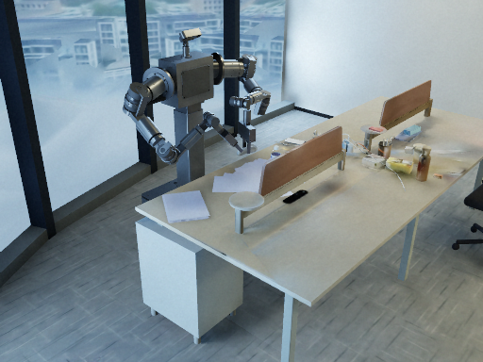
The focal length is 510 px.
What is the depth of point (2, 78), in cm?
338.1
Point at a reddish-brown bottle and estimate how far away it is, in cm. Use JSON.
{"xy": [422, 170], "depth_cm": 311.1}
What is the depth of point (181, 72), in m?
3.17
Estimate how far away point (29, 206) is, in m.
3.82
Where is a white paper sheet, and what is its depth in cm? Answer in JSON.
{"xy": [175, 205], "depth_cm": 283.0}
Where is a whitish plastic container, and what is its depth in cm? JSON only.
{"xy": [372, 163], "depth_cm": 329.9}
